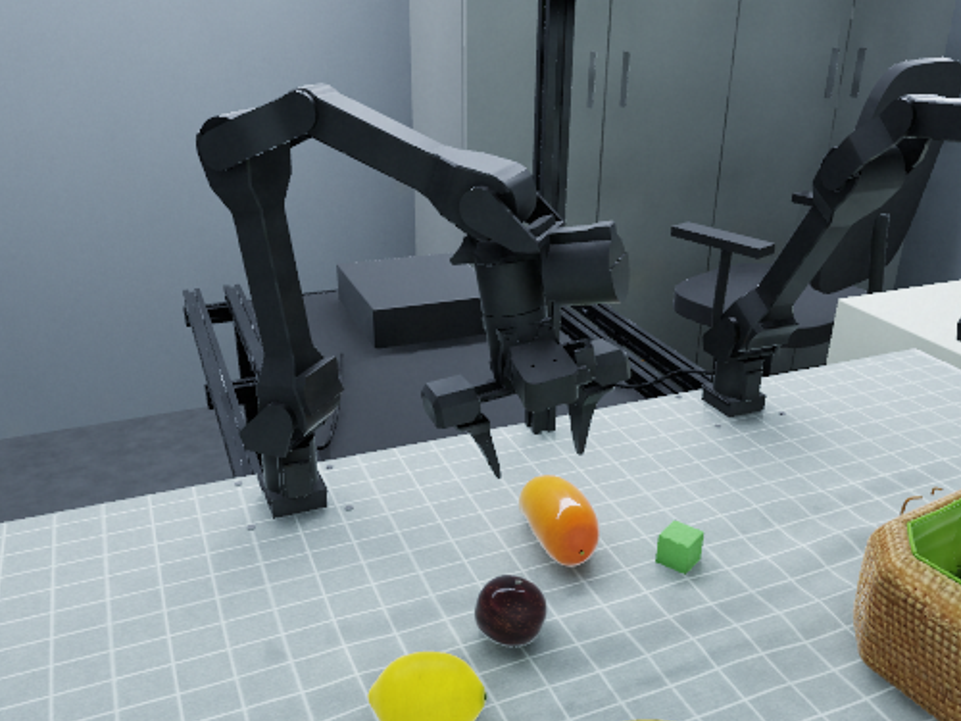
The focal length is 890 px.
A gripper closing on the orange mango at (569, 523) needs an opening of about 0.06 meters.
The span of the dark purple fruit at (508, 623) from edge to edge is 0.06 meters.
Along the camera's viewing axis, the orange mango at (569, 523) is 0.86 meters out.
